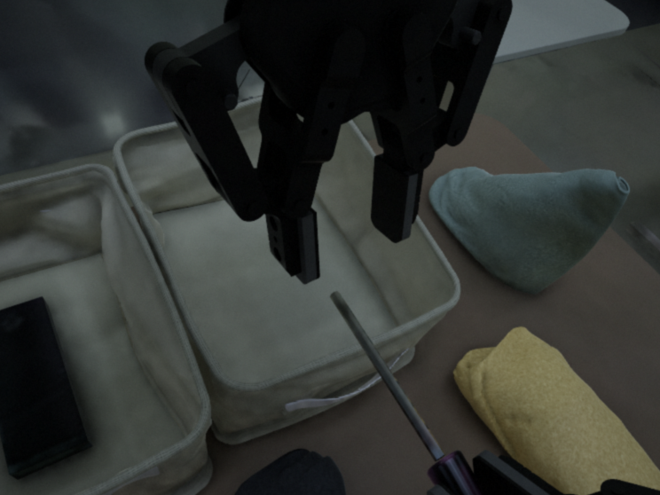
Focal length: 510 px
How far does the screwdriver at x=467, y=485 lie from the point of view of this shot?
223 mm

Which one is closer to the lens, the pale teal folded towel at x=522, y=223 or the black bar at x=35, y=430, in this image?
the black bar

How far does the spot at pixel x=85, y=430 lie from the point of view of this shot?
426 mm

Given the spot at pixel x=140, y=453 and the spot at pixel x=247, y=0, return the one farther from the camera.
the spot at pixel x=140, y=453

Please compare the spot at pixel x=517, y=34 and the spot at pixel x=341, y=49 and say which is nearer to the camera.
the spot at pixel x=341, y=49

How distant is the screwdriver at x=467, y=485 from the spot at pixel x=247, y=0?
209 mm

